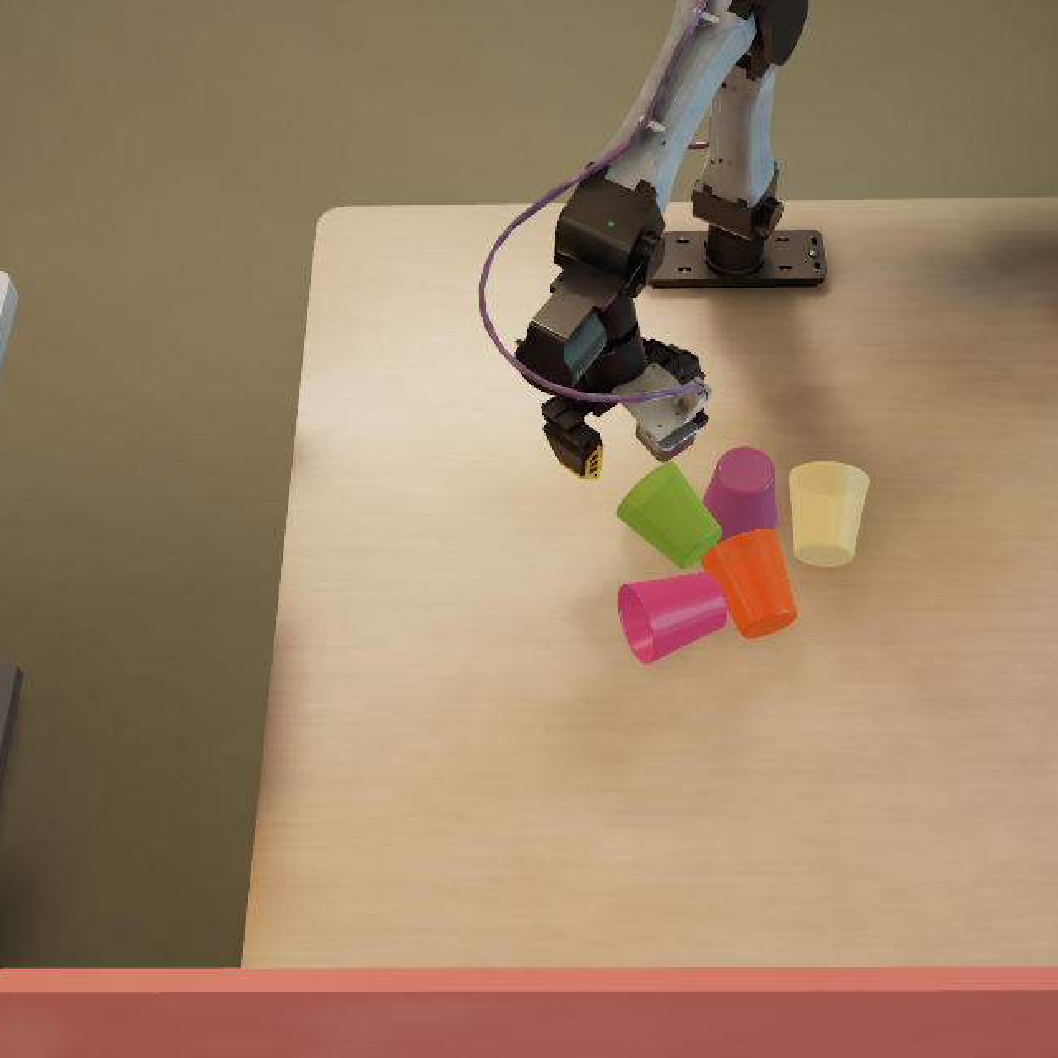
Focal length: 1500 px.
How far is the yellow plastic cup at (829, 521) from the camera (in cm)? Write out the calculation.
True size: about 10.3 cm
Edges: (829, 461), (829, 567)
Size in pixels = 567 - 461 = 106 px
Distance = focal length * true size / size in pixels = 1500 * 10.3 / 106 = 145.8 cm
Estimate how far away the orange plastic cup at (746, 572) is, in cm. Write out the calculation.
True size: about 10.2 cm
Edges: (734, 535), (767, 634)
Size in pixels = sqrt((767 - 734)^2 + (634 - 535)^2) = 104 px
Distance = focal length * true size / size in pixels = 1500 * 10.2 / 104 = 147.1 cm
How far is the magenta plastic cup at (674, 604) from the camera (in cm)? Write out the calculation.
True size: about 10.5 cm
Edges: (623, 630), (718, 583)
Size in pixels = sqrt((718 - 623)^2 + (630 - 583)^2) = 106 px
Distance = focal length * true size / size in pixels = 1500 * 10.5 / 106 = 148.6 cm
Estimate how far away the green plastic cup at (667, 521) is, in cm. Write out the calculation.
True size: about 6.6 cm
Edges: (647, 540), (697, 494)
Size in pixels = sqrt((697 - 647)^2 + (540 - 494)^2) = 68 px
Distance = focal length * true size / size in pixels = 1500 * 6.6 / 68 = 145.6 cm
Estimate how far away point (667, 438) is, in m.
1.305
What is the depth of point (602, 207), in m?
1.219
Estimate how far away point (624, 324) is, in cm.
129.5
